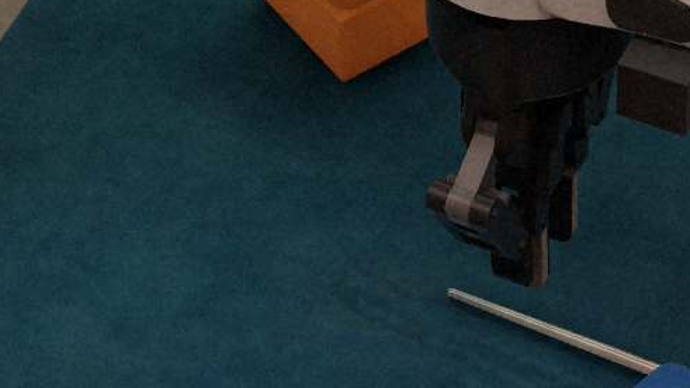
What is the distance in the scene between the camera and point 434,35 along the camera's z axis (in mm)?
1046

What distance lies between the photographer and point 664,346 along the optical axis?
1193 millimetres

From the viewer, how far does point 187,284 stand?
1.221 m

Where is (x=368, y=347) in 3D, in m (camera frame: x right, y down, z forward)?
(0.010, 0.062, 1.197)

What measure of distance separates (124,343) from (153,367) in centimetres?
1.8

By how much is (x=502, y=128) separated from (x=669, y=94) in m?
0.083

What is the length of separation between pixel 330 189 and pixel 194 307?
0.083 meters

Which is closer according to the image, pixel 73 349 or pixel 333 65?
pixel 73 349

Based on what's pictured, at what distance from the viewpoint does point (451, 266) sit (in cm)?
122.3

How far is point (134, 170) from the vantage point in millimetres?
1262

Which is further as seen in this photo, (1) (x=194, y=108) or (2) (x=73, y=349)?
(1) (x=194, y=108)

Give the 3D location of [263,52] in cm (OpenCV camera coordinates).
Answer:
(-3.6, -6.2, 130.3)

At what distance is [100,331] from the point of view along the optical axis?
1207 mm

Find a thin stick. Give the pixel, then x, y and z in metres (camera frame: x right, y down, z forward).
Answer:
[590, 345], at (0.098, 0.060, 1.189)

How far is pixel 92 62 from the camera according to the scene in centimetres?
130.2

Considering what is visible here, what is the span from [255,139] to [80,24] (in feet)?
0.345

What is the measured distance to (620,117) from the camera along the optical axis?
4.173 feet

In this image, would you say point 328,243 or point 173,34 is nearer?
point 328,243
